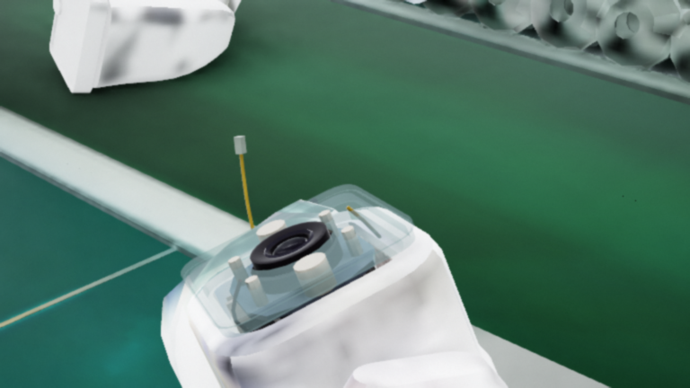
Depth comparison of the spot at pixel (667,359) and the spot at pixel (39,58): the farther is the spot at pixel (39,58).
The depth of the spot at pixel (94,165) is 62.2 cm.
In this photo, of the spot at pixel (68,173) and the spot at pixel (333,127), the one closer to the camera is the spot at pixel (68,173).
